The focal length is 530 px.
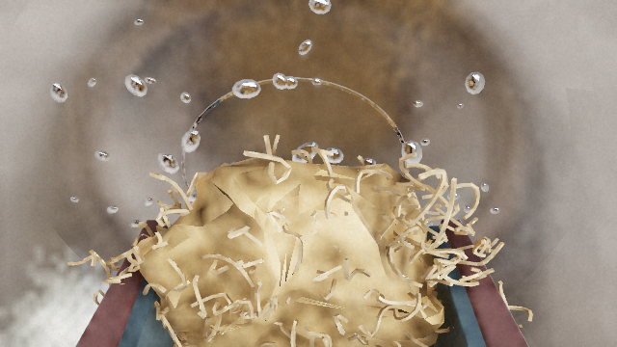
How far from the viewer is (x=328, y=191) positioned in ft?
0.275

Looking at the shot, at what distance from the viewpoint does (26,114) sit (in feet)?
0.402

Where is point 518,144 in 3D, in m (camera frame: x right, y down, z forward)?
(0.053, -0.007, 0.134)

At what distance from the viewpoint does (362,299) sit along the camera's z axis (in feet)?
0.310

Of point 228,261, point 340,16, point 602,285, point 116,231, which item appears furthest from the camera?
point 116,231

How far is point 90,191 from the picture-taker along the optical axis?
14.6cm

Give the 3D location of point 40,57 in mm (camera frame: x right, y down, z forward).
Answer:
(-57, -25, 113)

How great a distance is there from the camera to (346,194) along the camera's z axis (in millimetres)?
82

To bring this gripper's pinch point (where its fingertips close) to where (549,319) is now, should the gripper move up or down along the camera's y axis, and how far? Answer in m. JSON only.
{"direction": "down", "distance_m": 0.024}

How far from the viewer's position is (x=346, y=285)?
0.093 metres

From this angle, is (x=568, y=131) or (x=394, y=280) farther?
(x=568, y=131)

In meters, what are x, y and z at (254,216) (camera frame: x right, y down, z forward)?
(-0.008, 0.007, 0.083)

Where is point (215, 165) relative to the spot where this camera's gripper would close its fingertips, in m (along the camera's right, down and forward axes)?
(-0.024, -0.020, 0.015)

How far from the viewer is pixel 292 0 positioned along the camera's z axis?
112 millimetres

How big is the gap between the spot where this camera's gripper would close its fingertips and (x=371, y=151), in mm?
31

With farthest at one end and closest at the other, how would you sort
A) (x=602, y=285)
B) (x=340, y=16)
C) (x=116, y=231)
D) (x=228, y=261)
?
(x=116, y=231) → (x=602, y=285) → (x=340, y=16) → (x=228, y=261)

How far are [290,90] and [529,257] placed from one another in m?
0.084

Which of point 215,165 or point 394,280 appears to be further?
point 215,165

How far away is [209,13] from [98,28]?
2.4 cm

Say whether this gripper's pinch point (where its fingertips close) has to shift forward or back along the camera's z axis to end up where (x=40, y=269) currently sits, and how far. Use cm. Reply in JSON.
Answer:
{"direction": "forward", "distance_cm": 2.2}

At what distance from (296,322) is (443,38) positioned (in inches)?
2.70

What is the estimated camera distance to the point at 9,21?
101mm

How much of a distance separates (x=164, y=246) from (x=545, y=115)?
91 mm

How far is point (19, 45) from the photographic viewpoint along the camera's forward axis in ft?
0.353

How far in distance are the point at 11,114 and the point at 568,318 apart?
150 mm
